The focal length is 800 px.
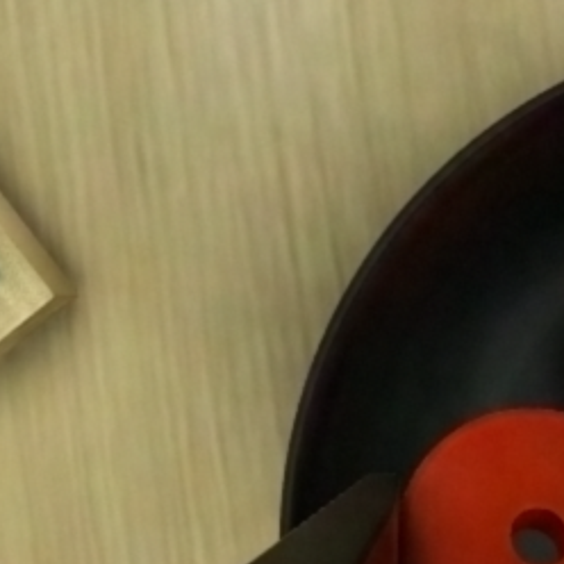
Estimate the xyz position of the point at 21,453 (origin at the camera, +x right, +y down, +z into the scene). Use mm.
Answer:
(-65, 44, 215)

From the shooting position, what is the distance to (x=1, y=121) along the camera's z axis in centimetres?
21.6

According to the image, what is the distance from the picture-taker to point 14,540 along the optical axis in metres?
0.216

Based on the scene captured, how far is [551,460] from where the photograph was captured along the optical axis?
4.05 inches

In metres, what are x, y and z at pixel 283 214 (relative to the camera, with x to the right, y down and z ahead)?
(0.001, -0.017, 0.203)

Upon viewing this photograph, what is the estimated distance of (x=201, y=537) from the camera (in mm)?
207

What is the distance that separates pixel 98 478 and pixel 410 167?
111 mm

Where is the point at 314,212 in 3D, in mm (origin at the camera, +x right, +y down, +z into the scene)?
(9, -17, 201)

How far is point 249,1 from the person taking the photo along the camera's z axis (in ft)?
0.670

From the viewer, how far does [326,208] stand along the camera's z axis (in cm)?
20.1

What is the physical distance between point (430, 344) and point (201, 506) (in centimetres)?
7.4

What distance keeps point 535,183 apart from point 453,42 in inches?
2.09

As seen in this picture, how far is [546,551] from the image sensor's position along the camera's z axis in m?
0.188

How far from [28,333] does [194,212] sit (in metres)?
0.051

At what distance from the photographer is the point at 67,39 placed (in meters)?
0.213

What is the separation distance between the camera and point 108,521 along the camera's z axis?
211 millimetres
